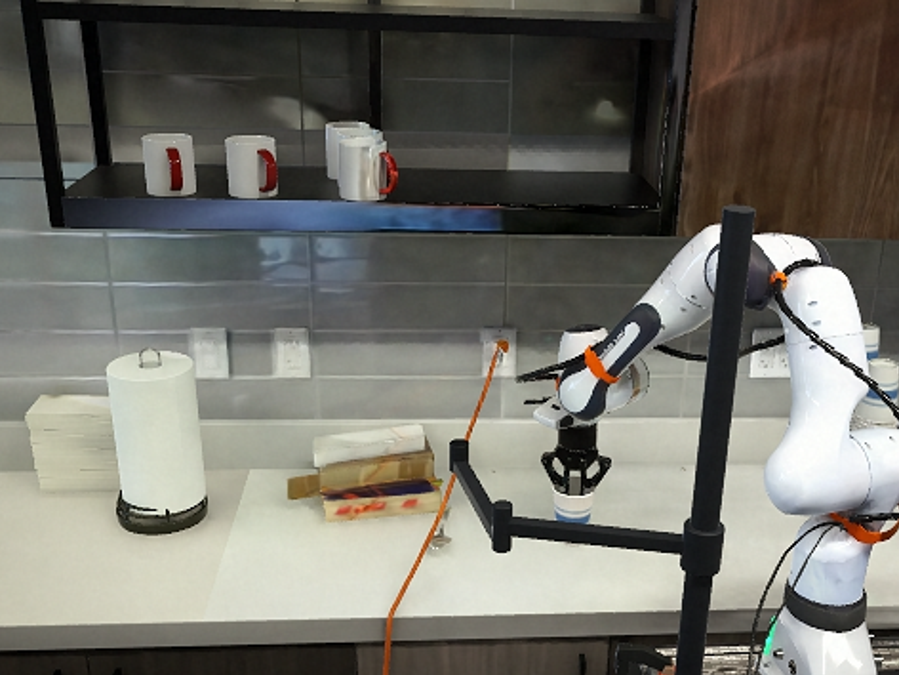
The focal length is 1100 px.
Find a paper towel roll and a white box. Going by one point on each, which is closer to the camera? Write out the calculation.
Paper towel roll: pixel (166, 389), depth ≈ 202.7 cm
White box: pixel (343, 449), depth ≈ 223.6 cm
Compare the depths: 202.7 < 223.6
Closer: paper towel roll
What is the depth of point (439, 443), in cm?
241.6
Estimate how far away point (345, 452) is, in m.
2.241
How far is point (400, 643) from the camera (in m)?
1.928
